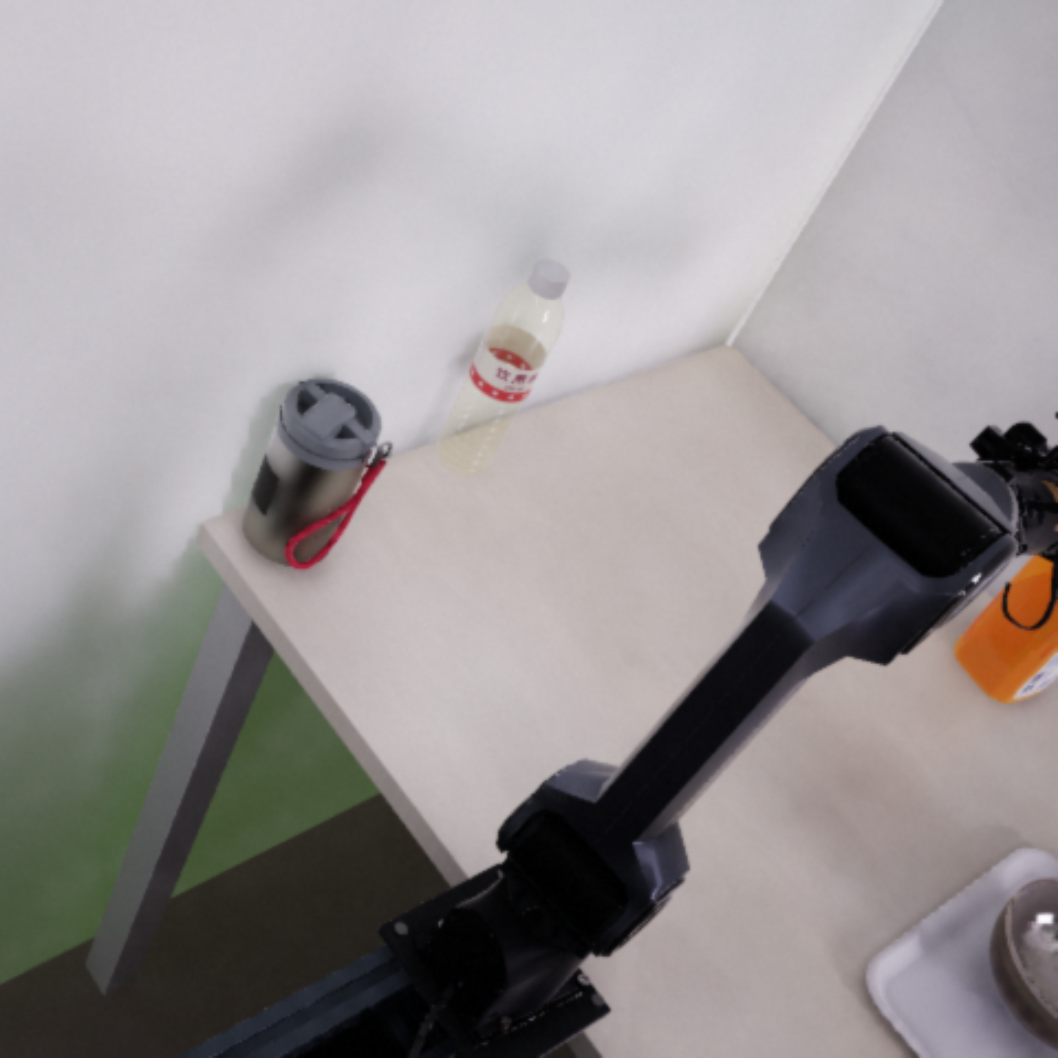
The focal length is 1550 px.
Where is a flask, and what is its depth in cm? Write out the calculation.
Position in the image: (298, 470)
Opposite edges: (288, 566), (351, 385)
Apparent size = √((351 - 288)² + (566 - 385)²) = 192 px
Physical size ≈ 15.0 cm
Depth = focal length × physical size / apparent size = 1550 × 15.0 / 192 = 121.1 cm
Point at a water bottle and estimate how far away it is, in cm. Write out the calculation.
Position in the image: (479, 404)
Opposite edges: (476, 353), (535, 382)
Apparent size = √((535 - 476)² + (382 - 353)²) = 66 px
Physical size ≈ 5.6 cm
Depth = focal length × physical size / apparent size = 1550 × 5.6 / 66 = 131.5 cm
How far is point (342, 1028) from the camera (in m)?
0.988
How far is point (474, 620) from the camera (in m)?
1.270
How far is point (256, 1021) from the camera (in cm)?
95.1
